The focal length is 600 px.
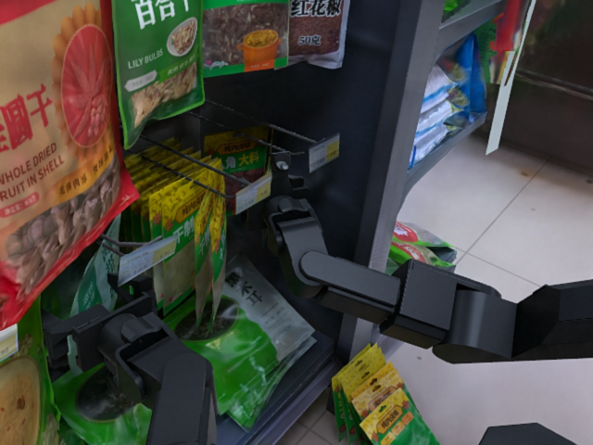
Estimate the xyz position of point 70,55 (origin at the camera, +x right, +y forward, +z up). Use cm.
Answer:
(-21.4, 56.9, 15.8)

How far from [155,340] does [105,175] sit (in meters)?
0.202

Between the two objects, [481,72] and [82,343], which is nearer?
[82,343]

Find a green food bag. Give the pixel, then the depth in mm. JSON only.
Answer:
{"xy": [173, 30], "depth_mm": 674}

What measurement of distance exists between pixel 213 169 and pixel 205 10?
0.724 ft

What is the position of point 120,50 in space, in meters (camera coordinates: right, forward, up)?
(-0.182, 0.622, 0.178)

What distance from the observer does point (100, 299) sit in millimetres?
808

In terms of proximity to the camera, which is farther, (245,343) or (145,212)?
(245,343)

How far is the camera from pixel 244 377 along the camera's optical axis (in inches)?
39.90

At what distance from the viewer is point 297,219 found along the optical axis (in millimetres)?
923

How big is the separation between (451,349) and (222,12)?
56.0 cm

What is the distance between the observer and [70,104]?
58.2 centimetres

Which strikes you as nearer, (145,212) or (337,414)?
(145,212)

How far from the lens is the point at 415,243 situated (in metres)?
1.345

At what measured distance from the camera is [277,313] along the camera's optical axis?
109.7 cm

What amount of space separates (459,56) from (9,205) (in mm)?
779

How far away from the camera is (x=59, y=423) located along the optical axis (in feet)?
2.647

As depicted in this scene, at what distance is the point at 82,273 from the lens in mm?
917
